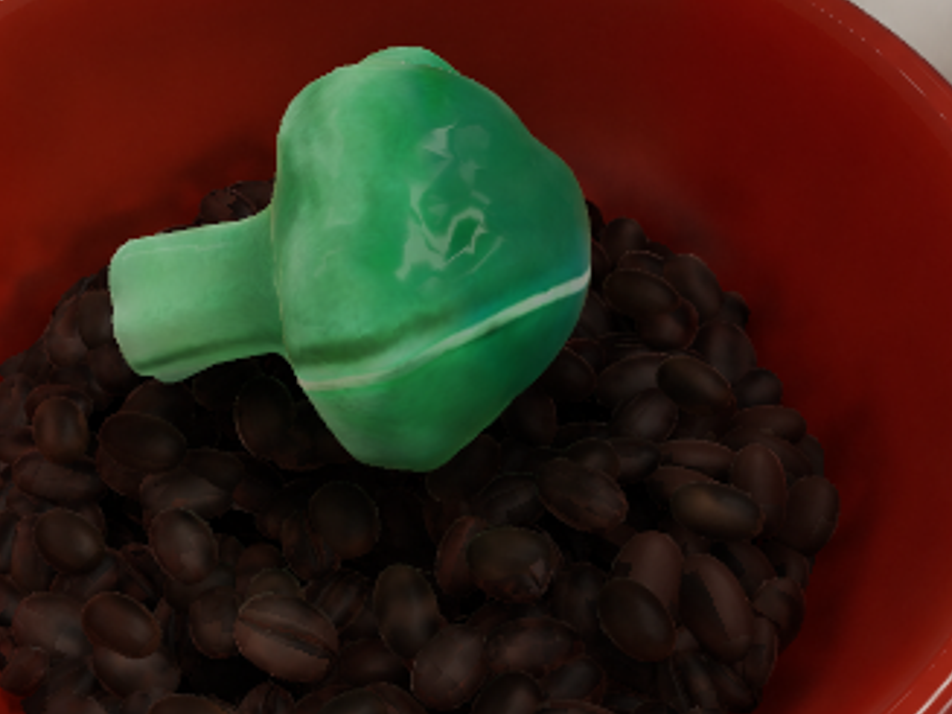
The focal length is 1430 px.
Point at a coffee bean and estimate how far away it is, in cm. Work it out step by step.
Pixel: (624, 295)
Endpoints: (605, 277), (673, 311)
Size in the image = sqrt((673 - 605)^2 + (311 - 277)^2) = 76 px
Real size ≈ 1.1 cm
Distance = focal length * real size / size in the image = 1430 * 1.1 / 76 = 20.7 cm
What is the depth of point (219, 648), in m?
0.178
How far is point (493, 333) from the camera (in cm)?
15.8
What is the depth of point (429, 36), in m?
0.235
